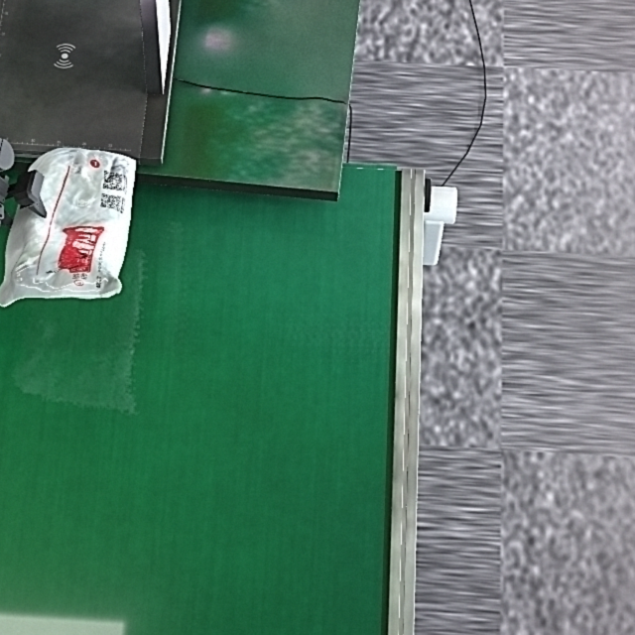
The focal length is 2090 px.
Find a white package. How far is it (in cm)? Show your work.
Position in the image: (80, 233)
Edge pixels: (13, 223), (127, 238)
Apparent span = sqrt((127 - 13)^2 + (238 - 223)^2) = 115 px
Real span ≈ 21.4 cm
Depth = focal length * real span / apparent span = 2090 * 21.4 / 115 = 388.9 cm
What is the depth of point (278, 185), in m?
3.984
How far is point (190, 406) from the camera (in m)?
3.876
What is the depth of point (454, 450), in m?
4.599
